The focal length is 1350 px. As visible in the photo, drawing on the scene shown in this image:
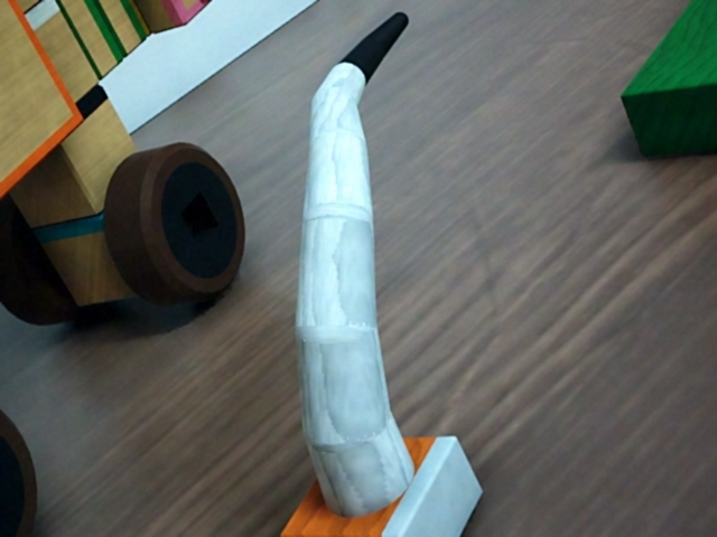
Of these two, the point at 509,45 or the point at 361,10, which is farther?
the point at 361,10

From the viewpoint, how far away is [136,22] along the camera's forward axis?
45.5cm

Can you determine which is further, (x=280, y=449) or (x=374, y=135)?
(x=374, y=135)

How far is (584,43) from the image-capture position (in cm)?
49.9

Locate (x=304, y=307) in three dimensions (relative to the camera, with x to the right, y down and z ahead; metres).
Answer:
(-0.011, 0.008, 0.269)

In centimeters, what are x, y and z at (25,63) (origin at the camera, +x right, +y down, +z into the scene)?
(-9.5, -5.9, 38.7)

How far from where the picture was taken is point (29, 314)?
45.8 cm

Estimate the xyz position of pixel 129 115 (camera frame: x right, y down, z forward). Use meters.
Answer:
(-0.108, -0.072, 0.639)

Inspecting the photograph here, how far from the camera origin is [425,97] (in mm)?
520

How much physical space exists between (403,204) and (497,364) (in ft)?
0.380

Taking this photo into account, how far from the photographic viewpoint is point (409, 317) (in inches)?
14.97

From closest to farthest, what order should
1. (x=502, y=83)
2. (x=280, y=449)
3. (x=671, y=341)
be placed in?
(x=671, y=341), (x=280, y=449), (x=502, y=83)

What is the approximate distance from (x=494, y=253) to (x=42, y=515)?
14.7 centimetres

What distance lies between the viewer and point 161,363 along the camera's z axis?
42.1cm

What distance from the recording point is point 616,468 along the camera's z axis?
288 mm

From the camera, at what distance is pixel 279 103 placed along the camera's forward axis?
0.587 metres

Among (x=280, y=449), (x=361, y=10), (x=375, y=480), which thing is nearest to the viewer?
(x=375, y=480)

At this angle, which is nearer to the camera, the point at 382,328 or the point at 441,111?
the point at 382,328

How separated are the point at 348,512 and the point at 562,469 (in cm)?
4.9

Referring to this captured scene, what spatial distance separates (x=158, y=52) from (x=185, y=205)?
236 mm

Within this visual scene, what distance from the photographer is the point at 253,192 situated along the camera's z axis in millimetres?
510

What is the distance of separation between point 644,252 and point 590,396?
60 mm

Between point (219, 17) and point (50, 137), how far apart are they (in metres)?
0.288
